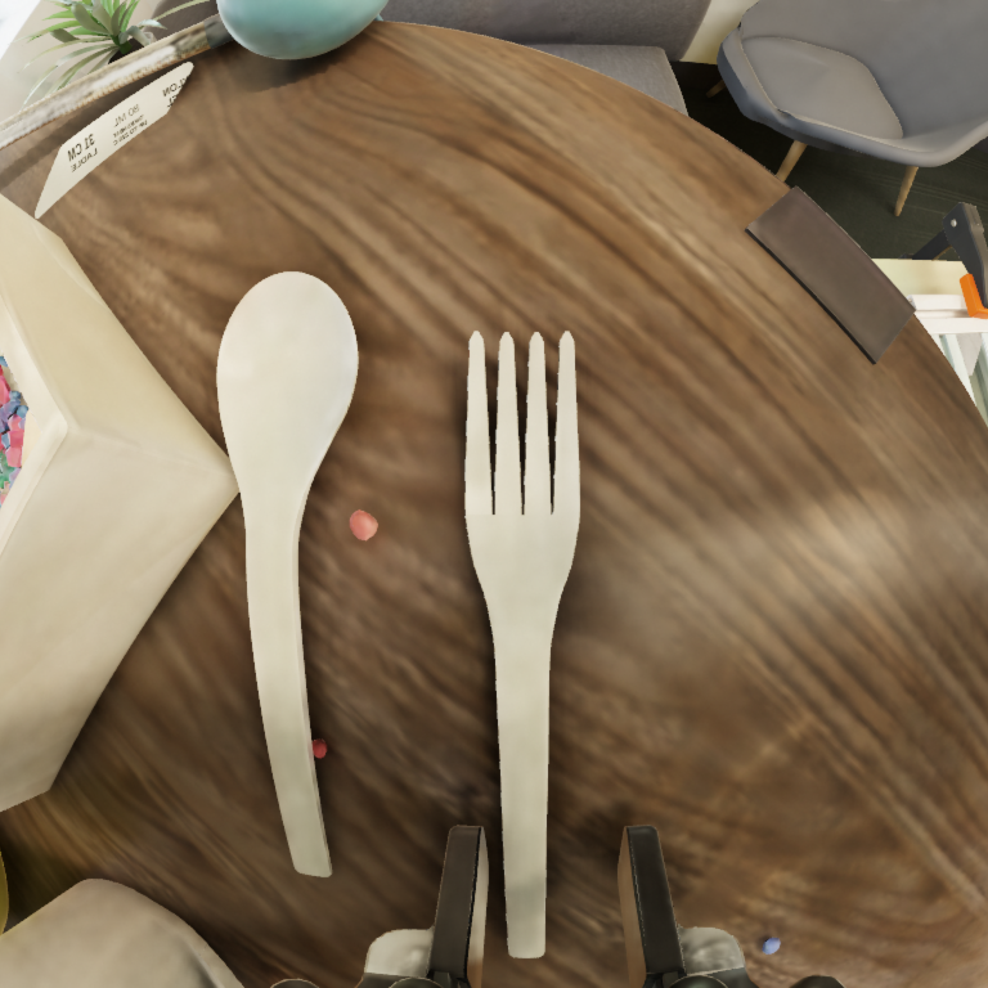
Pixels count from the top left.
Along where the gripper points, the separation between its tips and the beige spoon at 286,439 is 39 millimetres.
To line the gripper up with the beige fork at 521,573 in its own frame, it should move 7 millimetres to the left and 58 millimetres up.
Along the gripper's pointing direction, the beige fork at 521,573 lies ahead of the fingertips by 27 millimetres.
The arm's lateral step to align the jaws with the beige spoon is 61 millimetres to the left.
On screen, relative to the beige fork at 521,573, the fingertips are lower.
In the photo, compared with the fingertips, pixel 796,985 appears lower.
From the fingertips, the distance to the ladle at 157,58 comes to 283 millimetres.
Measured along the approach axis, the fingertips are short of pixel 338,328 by 46 millimetres.
